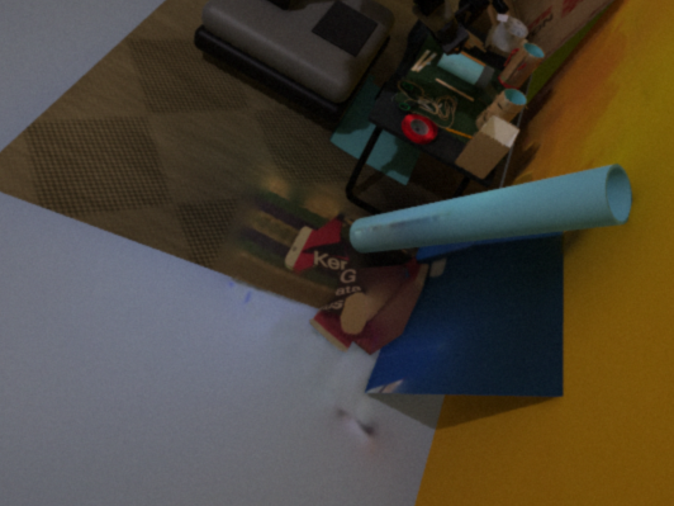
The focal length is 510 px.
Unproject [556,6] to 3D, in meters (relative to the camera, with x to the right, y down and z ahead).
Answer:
(0.805, -0.899, 1.859)

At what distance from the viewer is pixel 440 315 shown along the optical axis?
47.17 inches

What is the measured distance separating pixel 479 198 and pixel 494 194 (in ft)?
0.119

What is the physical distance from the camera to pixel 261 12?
1470 mm

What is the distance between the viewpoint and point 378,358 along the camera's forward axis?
1.259 metres

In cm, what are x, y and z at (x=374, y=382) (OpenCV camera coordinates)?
(8.9, 30.8, 120.5)

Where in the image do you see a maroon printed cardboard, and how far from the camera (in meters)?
[380,296], 1.317 meters

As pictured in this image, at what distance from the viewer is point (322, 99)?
149.9 centimetres

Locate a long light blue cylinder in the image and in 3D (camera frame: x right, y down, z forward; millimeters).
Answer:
(580, 190), at (423, -108, 875)

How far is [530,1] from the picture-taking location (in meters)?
2.099

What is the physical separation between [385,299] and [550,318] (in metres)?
0.460

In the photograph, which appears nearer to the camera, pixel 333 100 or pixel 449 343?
pixel 449 343

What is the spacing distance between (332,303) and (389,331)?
159 millimetres

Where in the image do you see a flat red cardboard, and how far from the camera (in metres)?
(309, 251), 1.352 metres

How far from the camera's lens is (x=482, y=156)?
131.8 cm

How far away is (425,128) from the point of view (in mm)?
1401

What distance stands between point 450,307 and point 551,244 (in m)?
0.266

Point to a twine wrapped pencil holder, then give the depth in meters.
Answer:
[503, 100], 1.364 meters

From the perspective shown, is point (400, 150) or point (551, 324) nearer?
point (551, 324)

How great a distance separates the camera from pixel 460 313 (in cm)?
114.9

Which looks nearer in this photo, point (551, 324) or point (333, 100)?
point (551, 324)
